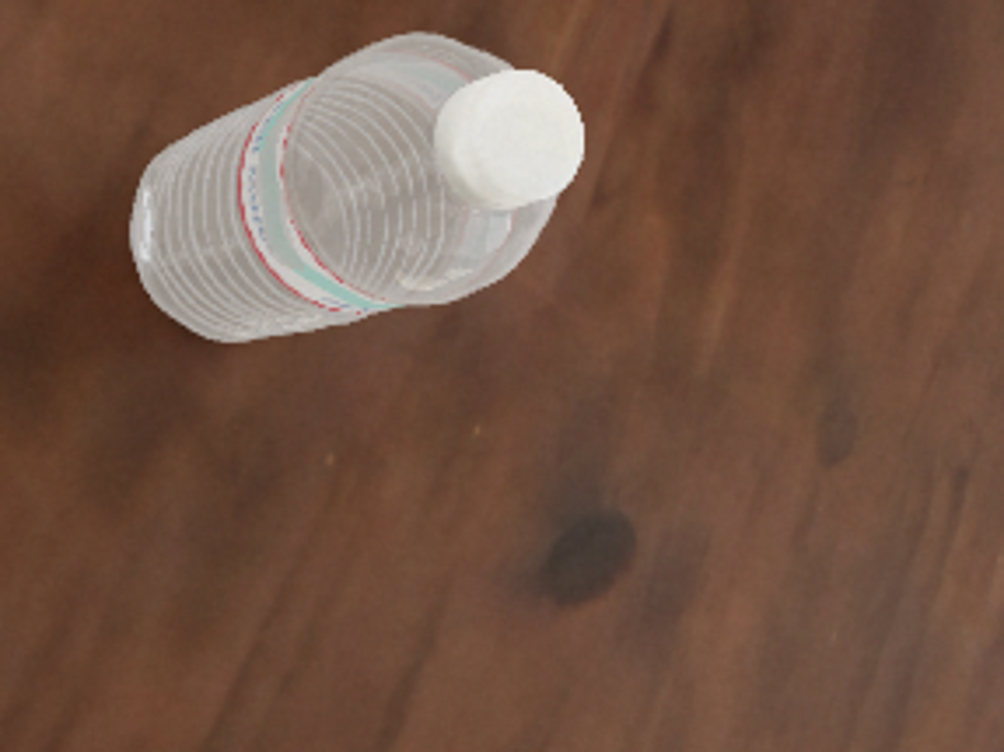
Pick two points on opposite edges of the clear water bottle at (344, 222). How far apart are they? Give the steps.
Real size ≈ 6.0 cm
Edge pixels: (294, 84), (376, 311)
Size in the image = √((376 − 294)² + (311 − 84)²) = 241 px
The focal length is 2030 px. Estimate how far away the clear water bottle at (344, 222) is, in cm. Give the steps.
Depth = focal length × real size ÷ size in the image = 2030 × 6.0 ÷ 241 = 50.5 cm
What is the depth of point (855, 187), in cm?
73.5
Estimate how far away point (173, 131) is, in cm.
60.0
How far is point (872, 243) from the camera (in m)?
0.737
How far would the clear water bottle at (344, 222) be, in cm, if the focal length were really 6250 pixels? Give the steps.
Depth = focal length × real size ÷ size in the image = 6250 × 6.0 ÷ 241 = 155.6 cm
